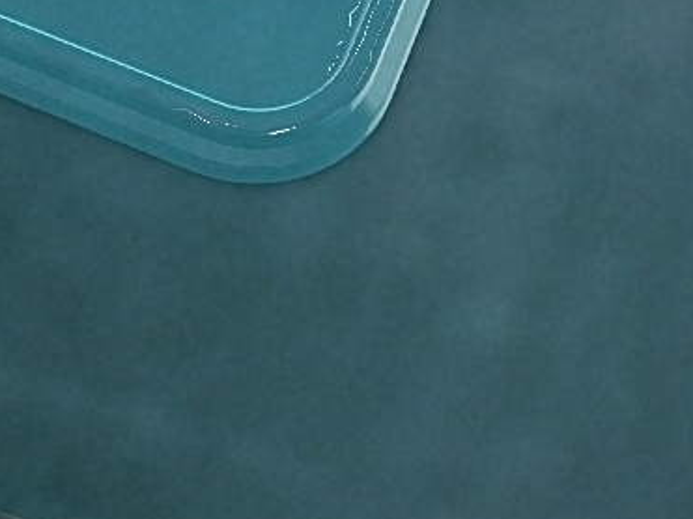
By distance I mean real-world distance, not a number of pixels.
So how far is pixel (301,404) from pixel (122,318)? 27 millimeters
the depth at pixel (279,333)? 190 millimeters
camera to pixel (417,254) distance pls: 197 millimeters
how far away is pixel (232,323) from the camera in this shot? 189 millimeters
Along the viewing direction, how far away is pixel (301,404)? 187 millimeters
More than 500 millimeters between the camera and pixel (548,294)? no
